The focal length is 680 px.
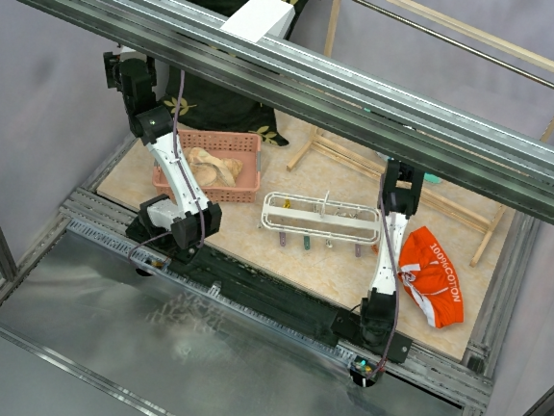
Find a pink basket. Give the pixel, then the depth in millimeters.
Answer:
(252,167), 2024 millimeters

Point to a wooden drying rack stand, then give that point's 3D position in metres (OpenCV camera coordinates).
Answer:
(522,55), at (0.546, -0.339, 1.502)

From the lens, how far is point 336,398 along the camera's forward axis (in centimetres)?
166.1

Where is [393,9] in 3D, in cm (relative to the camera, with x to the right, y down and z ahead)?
(33.7, -57.3, 195.6)

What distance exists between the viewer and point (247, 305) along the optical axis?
1761 mm

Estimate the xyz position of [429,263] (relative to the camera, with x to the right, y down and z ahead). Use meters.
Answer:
(0.417, 0.151, 1.851)

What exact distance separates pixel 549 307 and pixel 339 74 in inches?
35.44

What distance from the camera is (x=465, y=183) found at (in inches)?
31.60

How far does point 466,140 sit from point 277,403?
1028 millimetres

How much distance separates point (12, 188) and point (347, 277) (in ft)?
2.886

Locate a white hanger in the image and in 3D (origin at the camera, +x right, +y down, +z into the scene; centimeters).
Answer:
(268, 207), at (-2.2, -0.1, 185.0)

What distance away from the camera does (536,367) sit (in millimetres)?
1348

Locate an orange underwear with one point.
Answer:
(433, 273)

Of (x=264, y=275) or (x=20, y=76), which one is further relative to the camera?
(x=264, y=275)

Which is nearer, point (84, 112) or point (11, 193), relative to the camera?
point (11, 193)

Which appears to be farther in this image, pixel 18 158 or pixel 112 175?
pixel 112 175

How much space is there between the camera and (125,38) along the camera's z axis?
2.972ft

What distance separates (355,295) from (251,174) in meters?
0.483

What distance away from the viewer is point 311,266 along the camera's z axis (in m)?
1.833

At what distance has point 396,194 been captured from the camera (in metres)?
1.621

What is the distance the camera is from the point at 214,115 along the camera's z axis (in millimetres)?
2118
